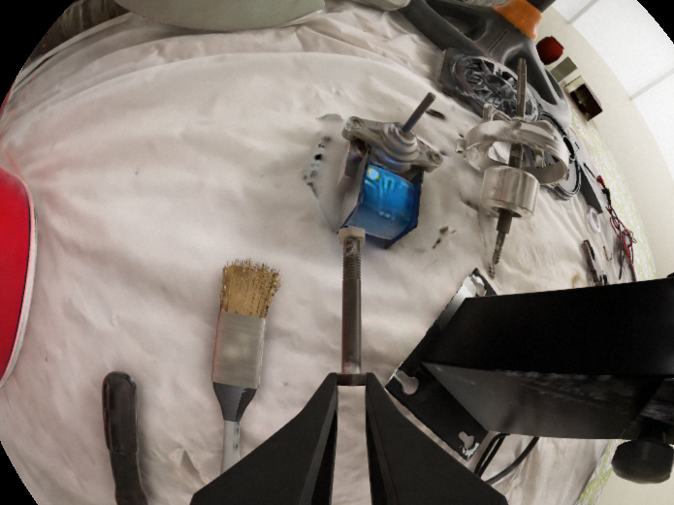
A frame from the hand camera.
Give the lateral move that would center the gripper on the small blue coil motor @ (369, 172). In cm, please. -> 0.9 centimeters right.
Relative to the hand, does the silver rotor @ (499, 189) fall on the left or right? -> Right.
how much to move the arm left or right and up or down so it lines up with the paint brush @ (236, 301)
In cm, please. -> 5.7 centimeters left / 2.2 centimeters up.
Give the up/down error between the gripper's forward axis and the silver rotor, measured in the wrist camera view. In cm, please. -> 7.4 centimeters up.
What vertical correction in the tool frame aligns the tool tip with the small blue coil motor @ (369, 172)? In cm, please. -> 8.0 centimeters up.
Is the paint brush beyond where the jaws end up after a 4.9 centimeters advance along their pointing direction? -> No.
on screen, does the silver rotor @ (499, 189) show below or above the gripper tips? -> Above.
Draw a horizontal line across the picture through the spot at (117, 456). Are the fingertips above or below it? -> Above.
